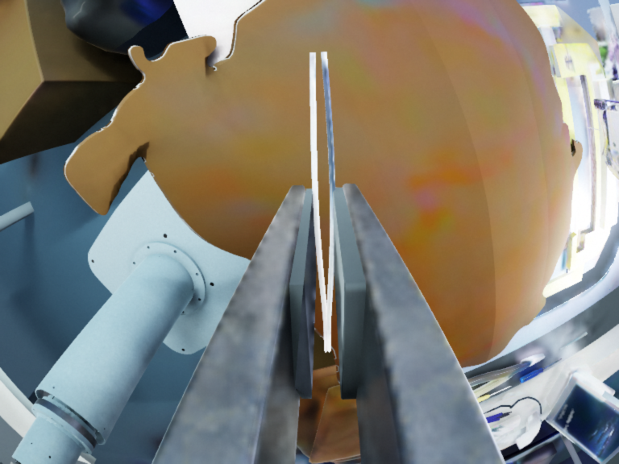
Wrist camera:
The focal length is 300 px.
For this photo, is the crumpled white cloth at pixel (496, 430) or the thin tweezers at pixel (330, 154) closer to the camera?
The thin tweezers.
What depth does the camera see pixel (115, 365) at (centimetres)?
43.5cm.
Pixel (371, 36) vs pixel (168, 312): is the first one nearer the camera?
Yes.
which of pixel (101, 17) and pixel (101, 184) does the camera see from farther away
Pixel (101, 17).
Check if pixel (188, 325) is closer to camera than pixel (446, 300).
No.
Say how far pixel (115, 365) is from the thin tweezers at pixel (330, 154). (Unit: centimetres)
57.9cm.
